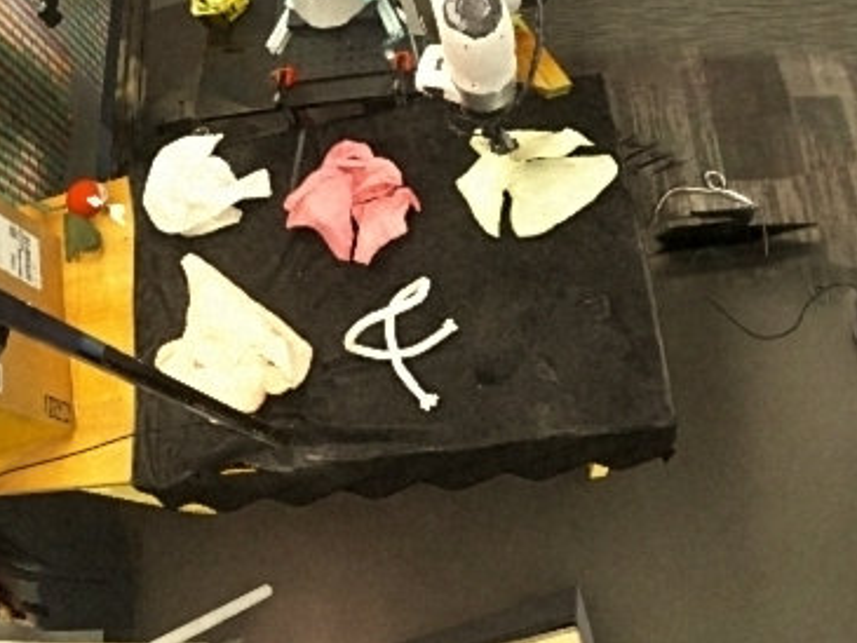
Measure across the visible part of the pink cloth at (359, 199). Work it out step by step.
Real span ≈ 16.5 cm
Edge pixels: (324, 239), (392, 164)
Apparent span = √((392 - 324)² + (239 - 164)²) = 101 px
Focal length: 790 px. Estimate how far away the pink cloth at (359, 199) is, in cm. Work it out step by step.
Depth = focal length · real span / apparent span = 790 · 16.5 / 101 = 129.1 cm
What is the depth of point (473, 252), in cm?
122.1
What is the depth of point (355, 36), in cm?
141.1
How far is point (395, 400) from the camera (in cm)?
119.6
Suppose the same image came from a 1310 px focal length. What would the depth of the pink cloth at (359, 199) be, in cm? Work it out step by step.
Depth = focal length · real span / apparent span = 1310 · 16.5 / 101 = 214.0 cm
